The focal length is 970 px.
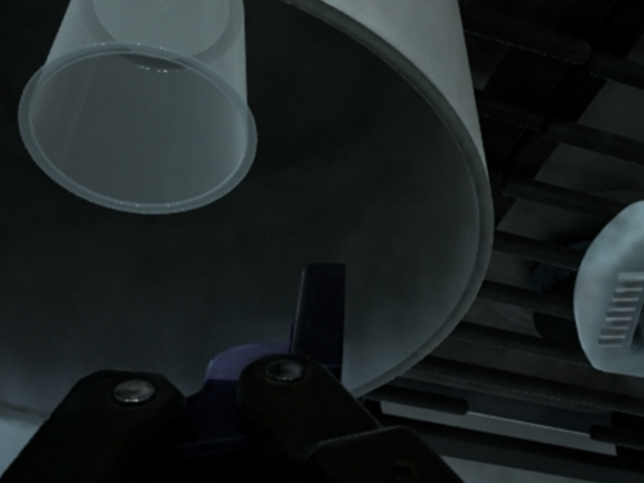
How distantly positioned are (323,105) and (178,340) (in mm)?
103

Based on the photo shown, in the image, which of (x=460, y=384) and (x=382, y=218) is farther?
(x=460, y=384)

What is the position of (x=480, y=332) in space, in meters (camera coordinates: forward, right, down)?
(0.492, 0.081, 0.046)

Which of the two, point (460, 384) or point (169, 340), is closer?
point (169, 340)

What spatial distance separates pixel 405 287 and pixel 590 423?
376 mm

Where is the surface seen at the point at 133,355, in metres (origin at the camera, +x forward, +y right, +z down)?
(0.356, -0.069, 0.042)

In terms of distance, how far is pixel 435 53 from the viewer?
0.231 m

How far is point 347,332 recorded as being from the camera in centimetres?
33.7

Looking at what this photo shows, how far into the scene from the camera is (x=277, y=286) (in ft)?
1.211

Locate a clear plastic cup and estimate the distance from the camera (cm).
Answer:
(122, 40), 26.6 cm

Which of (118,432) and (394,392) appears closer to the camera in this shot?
(118,432)

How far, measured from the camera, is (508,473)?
2.183ft

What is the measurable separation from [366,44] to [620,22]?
0.577 ft

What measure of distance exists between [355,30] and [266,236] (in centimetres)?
18.8

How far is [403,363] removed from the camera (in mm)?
307

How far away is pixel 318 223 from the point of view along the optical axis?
0.378m

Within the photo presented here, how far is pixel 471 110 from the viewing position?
0.246 m

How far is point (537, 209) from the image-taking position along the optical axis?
1.671ft
